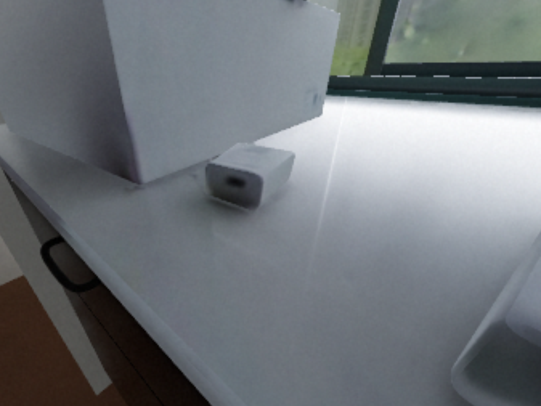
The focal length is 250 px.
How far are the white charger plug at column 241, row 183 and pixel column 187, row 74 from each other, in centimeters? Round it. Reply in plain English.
Straight-line distance, the white charger plug at column 241, row 183 to pixel column 187, row 74: 10 cm.
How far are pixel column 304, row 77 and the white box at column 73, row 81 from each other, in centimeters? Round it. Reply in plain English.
Straight-line distance, pixel column 304, row 77 to the white box at column 73, row 81: 26 cm.
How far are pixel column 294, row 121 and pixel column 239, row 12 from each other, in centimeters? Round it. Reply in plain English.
Straight-line distance, pixel column 294, row 121 to pixel column 239, row 12: 16 cm.
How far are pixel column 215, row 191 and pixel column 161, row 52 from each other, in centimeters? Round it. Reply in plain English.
Straight-line distance, pixel column 215, row 191 to pixel column 161, row 52: 9 cm.
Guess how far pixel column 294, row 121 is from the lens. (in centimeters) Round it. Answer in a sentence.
Along the camera's viewing axis, pixel column 294, row 121 is 35 cm out.
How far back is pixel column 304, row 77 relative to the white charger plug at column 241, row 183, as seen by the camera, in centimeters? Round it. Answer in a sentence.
How much farther pixel column 304, row 77 is than the white charger plug at column 241, row 183 from the camera: 20 cm.
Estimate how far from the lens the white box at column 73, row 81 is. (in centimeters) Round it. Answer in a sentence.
The range from the camera to the white box at column 73, row 81 is 16 cm.
